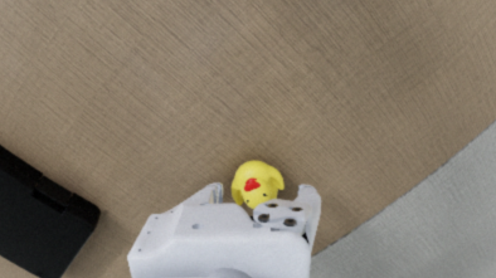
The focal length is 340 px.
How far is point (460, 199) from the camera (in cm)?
25.1
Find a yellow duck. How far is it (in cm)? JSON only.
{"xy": [252, 183], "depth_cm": 19.4}
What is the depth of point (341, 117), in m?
0.201
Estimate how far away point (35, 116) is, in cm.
18.7
